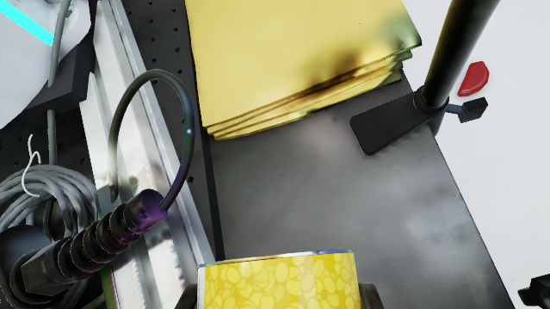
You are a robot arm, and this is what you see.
**lateral delta fingertips to the yellow cloth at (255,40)**
1.1 in left

**If I'm looking through this camera, how far away is the yellow cloth?**
around 9.8 in

**How should the TCP move vertically in its camera image, up or down, to point straight at the yellow cloth?**
up

